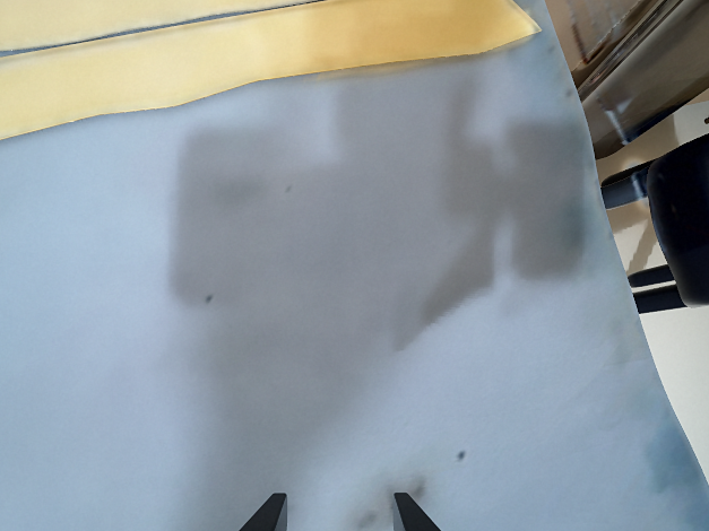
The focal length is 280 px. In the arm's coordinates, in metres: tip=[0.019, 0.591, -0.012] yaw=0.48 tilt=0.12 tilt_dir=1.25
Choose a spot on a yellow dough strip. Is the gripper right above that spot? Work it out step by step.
Yellow dough strip: pixel (262, 38)
Where the gripper would land: (332, 435)
Error right in the picture ≈ -0.035 m
Error up in the picture ≈ 0.191 m
Picture right, in the arm's axes = (cos(yaw), sin(yaw)) = (cos(0.48), sin(0.48)) = (0.887, 0.462)
Picture up, in the arm's axes = (-sin(yaw), cos(yaw)) = (-0.462, 0.887)
Move = error right × picture right + error up × picture up = -0.035 × (0.887, 0.462) + 0.191 × (-0.462, 0.887) = (-0.119, 0.153) m
Goal = tip + move = (0.019, 0.591) + (-0.119, 0.153) = (-0.100, 0.744) m
Length of the move = √((-0.119)² + 0.153²) = 0.194 m
Lined up (within 0.02 m)? 0.194 ≥ 0.02, so no
